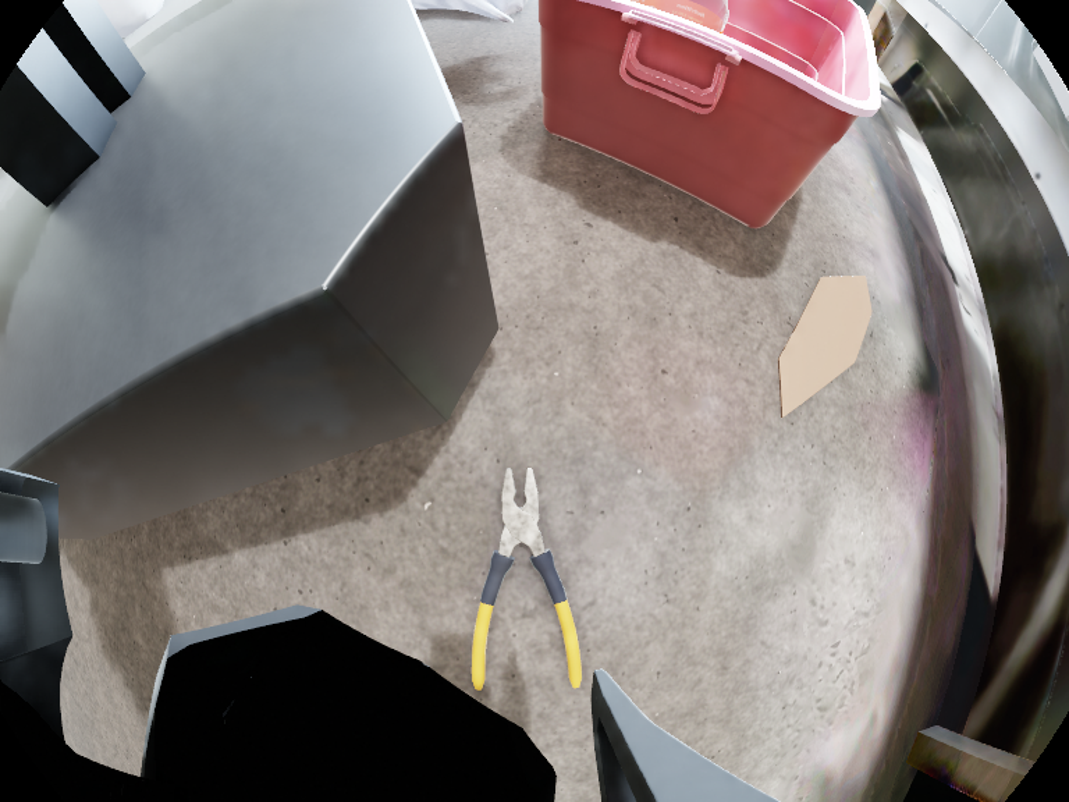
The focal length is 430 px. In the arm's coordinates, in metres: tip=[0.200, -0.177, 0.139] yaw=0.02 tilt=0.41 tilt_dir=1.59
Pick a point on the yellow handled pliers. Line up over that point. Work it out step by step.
Yellow handled pliers: pixel (518, 518)
Going straight down, the gripper lands at: (524, 573)
Error right in the picture ~ -0.005 m
Error up in the picture ~ 0.047 m
Picture right, in the arm's axes = (cos(yaw), sin(yaw)) = (cos(0.02), sin(0.02)) = (1.000, 0.020)
Picture up, in the arm's axes = (-sin(yaw), cos(yaw)) = (-0.020, 1.000)
Move = error right * picture right + error up * picture up = -0.005 * (1.000, 0.020) + 0.047 * (-0.020, 1.000) = (-0.006, 0.047) m
New position = tip + move = (0.200, -0.177) + (-0.006, 0.047) = (0.194, -0.130) m
Length of the move = sqrt((-0.006)**2 + 0.047**2) = 0.047 m
Lined up already (within 0.02 m)? 0.047 >= 0.02, so no
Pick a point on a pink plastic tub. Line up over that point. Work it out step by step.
Pink plastic tub: pixel (643, 95)
Going straight down, the gripper lands at: (524, 573)
Error right in the picture ~ 0.111 m
Error up in the picture ~ 0.415 m
Picture right, in the arm's axes = (cos(yaw), sin(yaw)) = (cos(0.02), sin(0.02)) = (1.000, 0.020)
Picture up, in the arm's axes = (-sin(yaw), cos(yaw)) = (-0.020, 1.000)
Move = error right * picture right + error up * picture up = 0.111 * (1.000, 0.020) + 0.415 * (-0.020, 1.000) = (0.103, 0.417) m
New position = tip + move = (0.200, -0.177) + (0.103, 0.417) = (0.303, 0.240) m
Length of the move = sqrt(0.103**2 + 0.417**2) = 0.430 m
Lined up already (within 0.02 m)? 0.430 >= 0.02, so no
